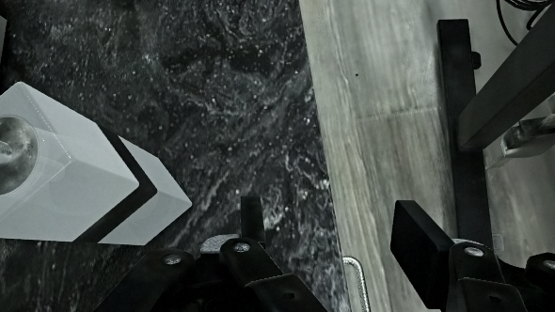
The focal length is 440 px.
The jaws are nearer to one of point 171,135 and point 297,203, namely point 297,203.
